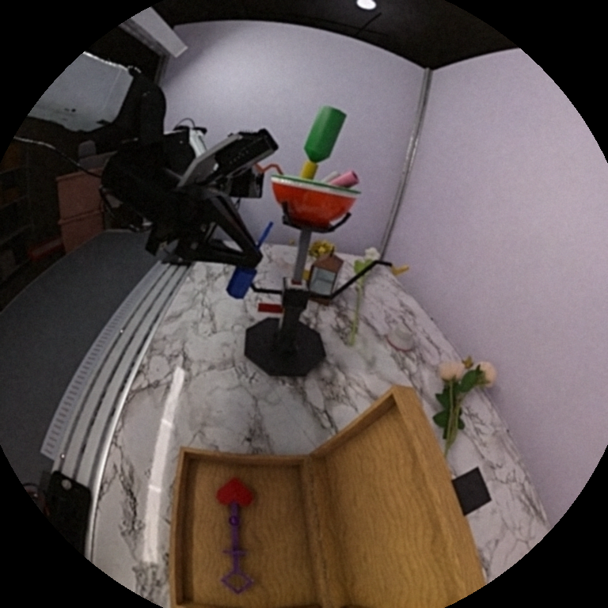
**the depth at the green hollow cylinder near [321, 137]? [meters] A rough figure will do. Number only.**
0.23

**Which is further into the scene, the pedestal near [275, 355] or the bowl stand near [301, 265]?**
pedestal

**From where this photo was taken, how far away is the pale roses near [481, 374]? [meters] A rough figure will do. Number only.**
0.36

